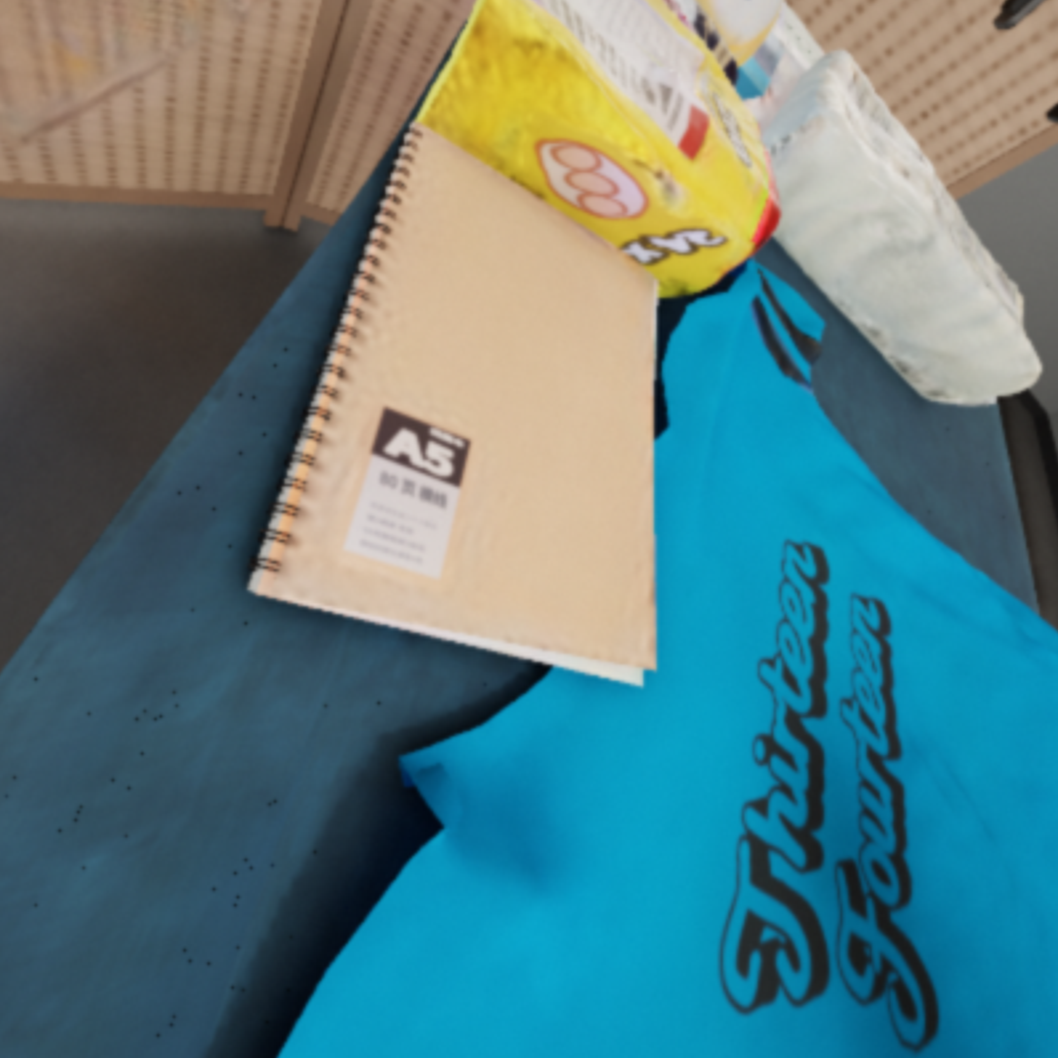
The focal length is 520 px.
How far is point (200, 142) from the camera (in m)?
0.83
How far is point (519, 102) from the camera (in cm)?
21.7
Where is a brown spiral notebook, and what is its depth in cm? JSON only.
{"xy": [538, 442], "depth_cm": 21.2}
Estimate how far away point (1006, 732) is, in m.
0.38
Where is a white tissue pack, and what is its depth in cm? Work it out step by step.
Location: (881, 251)
Edge pixels: (768, 88), (1001, 395)
Size in the image = sqrt((1001 - 768)^2 + (395 - 88)^2) = 385 px
Actual size: about 32.7 cm
Depth = focal length * actual size / size in the image = 520 * 32.7 / 385 = 44.2 cm
